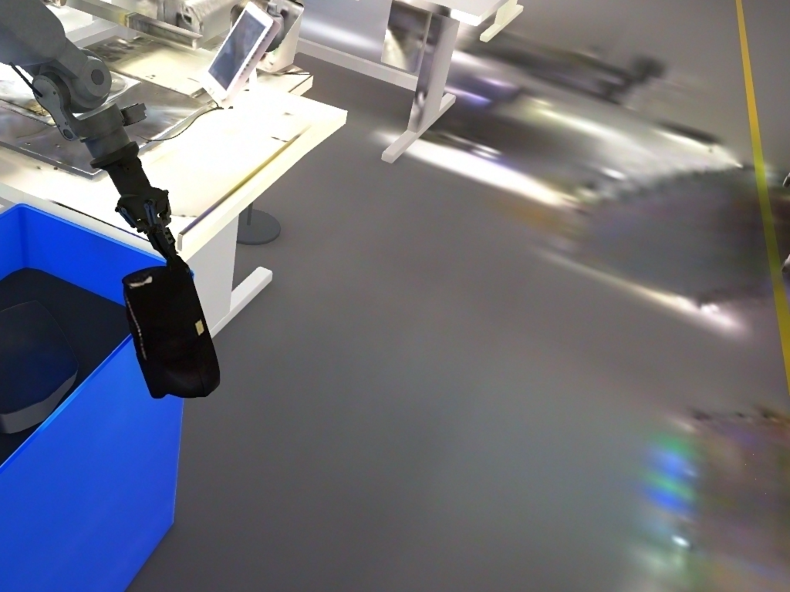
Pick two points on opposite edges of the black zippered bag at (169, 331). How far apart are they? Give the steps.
Real size ~ 12.4 cm
Endpoints: (133, 343), (205, 321)
Size in the image = sqrt((205 - 133)**2 + (343 - 321)**2) = 75 px
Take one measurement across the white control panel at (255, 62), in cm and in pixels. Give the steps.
Real size ~ 23.1 cm
Endpoints: (227, 109), (279, 23)
Size in the image = sqrt((279 - 227)**2 + (109 - 23)**2) = 100 px
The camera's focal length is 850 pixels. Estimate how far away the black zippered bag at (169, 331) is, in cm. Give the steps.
Depth = focal length * real size / size in the image = 850 * 12.4 / 75 = 140.5 cm
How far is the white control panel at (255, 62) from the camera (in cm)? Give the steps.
Depth = focal length * real size / size in the image = 850 * 23.1 / 100 = 196.3 cm
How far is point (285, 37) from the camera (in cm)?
237.2
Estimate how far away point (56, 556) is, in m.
1.455
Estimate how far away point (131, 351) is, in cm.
144.9
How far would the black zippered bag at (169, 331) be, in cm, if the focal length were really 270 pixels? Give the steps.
Depth = focal length * real size / size in the image = 270 * 12.4 / 75 = 44.6 cm
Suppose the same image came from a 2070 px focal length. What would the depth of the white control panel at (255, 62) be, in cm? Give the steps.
Depth = focal length * real size / size in the image = 2070 * 23.1 / 100 = 478.2 cm
